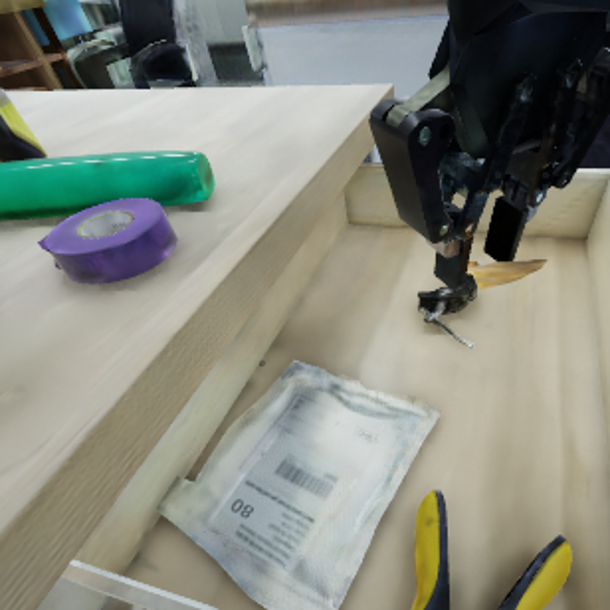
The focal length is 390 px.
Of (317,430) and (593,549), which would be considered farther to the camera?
(317,430)

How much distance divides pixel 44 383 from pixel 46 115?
565 millimetres

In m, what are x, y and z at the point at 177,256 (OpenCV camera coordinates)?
(-0.076, -0.023, 0.286)

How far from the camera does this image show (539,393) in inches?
11.91

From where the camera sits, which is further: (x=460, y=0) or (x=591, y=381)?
(x=591, y=381)

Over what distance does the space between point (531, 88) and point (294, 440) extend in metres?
0.262

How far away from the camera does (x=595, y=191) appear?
439 millimetres

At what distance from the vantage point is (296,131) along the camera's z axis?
456mm

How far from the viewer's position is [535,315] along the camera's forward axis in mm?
380

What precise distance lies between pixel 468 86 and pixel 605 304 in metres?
0.301

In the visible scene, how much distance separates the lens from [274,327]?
433mm

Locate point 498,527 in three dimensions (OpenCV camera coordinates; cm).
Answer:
(13.7, 15.7, 22.2)

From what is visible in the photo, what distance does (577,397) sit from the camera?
0.953 ft

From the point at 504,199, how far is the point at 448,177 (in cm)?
5.1

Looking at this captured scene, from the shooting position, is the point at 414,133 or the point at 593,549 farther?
the point at 593,549

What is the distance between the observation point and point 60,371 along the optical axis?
0.212m

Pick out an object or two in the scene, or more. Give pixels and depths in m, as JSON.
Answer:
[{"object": "green cylinder", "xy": [18, 181], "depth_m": 0.356}, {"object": "purple tape roll", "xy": [139, 224], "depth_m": 0.281}, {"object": "pouch", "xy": [321, 511], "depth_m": 0.253}]

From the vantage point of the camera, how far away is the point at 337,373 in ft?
1.228
